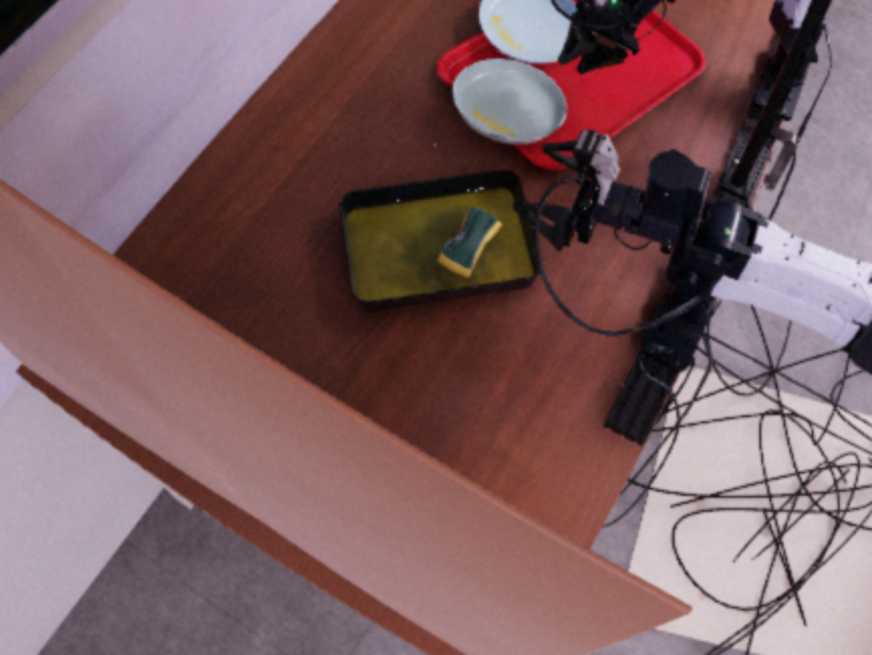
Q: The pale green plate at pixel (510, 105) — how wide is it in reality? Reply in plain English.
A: 0.18 meters, roughly.
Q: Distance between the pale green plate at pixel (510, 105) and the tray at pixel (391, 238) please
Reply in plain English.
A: My estimate is 0.31 meters.
